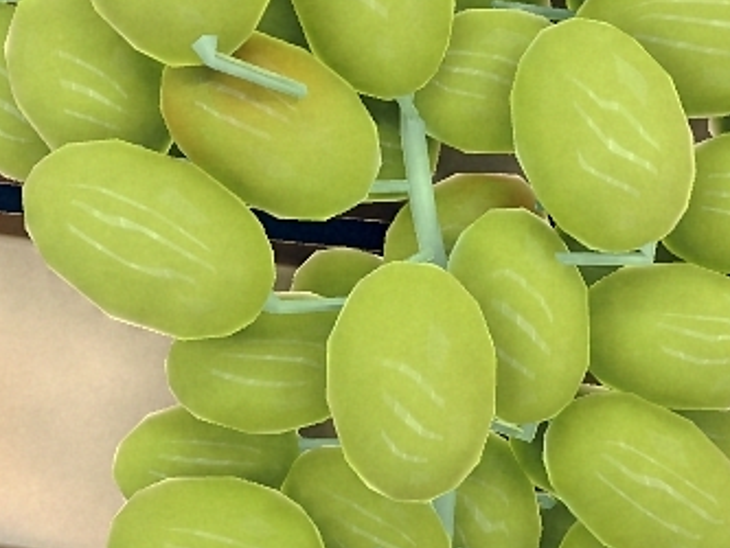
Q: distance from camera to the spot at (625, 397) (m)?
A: 0.094
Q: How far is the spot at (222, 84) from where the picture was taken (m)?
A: 0.081
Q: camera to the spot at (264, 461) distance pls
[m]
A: 0.107
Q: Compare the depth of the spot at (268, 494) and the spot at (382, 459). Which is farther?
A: spot at (268, 494)
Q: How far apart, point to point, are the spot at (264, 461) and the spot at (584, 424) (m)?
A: 0.045
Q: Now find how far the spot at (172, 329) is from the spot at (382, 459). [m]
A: 0.027
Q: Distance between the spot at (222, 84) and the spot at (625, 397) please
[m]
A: 0.060
